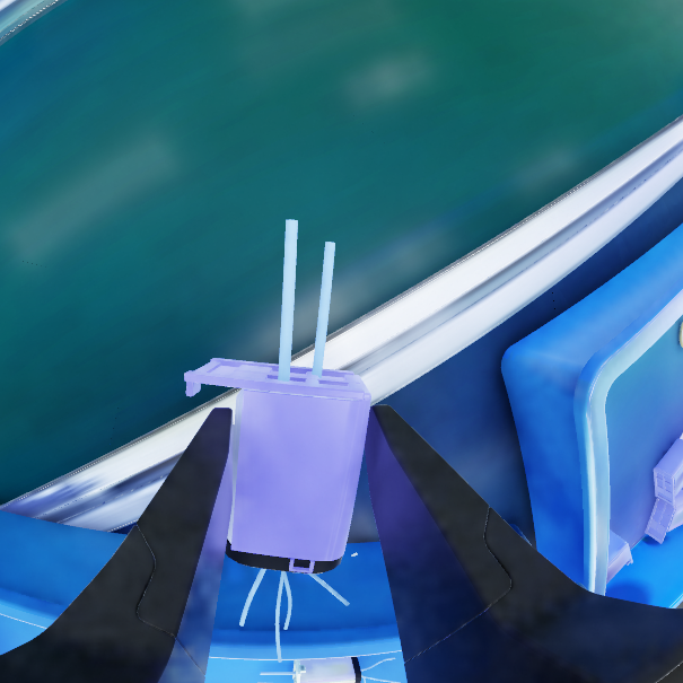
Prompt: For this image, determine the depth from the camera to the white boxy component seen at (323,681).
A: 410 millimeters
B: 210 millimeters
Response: B

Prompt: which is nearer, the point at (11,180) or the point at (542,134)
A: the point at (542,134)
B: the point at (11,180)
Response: B

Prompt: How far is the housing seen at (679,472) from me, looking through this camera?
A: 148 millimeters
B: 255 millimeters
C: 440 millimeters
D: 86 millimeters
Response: B

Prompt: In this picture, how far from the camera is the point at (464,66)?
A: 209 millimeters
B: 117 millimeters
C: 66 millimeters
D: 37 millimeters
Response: A

